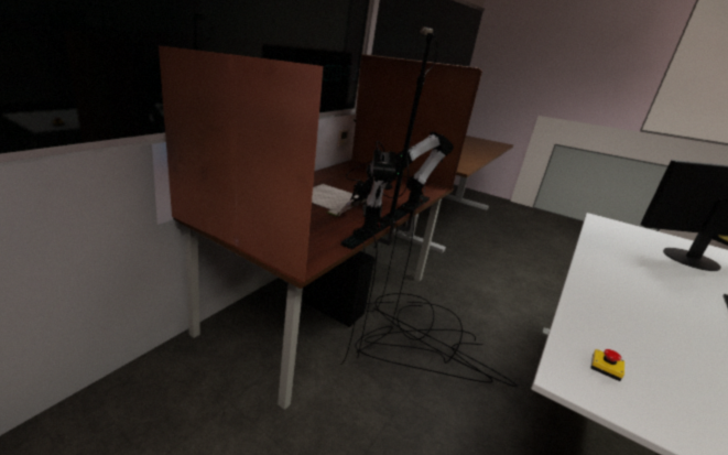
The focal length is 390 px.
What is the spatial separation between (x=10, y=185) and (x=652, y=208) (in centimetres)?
257.8

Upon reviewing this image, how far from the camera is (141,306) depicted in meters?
1.799

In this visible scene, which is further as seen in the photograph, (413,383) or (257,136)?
(413,383)

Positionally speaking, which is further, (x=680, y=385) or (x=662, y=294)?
(x=662, y=294)

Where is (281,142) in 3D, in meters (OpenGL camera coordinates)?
(-0.291, 0.292, -1.305)

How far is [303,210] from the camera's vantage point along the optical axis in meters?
1.352

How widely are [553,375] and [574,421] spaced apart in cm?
118.7

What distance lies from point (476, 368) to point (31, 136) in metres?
2.330

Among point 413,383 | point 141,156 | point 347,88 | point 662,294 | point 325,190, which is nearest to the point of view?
point 141,156

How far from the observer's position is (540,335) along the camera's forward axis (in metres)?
2.724

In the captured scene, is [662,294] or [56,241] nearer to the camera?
[56,241]

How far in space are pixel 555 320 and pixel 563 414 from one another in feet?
3.281

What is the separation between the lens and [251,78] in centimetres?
128.3

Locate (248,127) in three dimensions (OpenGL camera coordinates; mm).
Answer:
(-427, 365, -1361)

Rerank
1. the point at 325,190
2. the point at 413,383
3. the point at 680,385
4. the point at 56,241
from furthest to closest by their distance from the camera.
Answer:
the point at 325,190 → the point at 413,383 → the point at 56,241 → the point at 680,385

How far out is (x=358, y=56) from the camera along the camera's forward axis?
279.6 centimetres

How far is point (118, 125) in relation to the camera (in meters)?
1.451

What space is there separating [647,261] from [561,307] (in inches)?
29.83

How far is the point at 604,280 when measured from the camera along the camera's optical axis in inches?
69.44

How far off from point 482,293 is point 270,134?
223.3 centimetres

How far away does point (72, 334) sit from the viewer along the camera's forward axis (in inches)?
60.04

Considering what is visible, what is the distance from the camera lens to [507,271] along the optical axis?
3436 mm

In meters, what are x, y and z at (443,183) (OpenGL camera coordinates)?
(0.497, 0.304, -2.763)
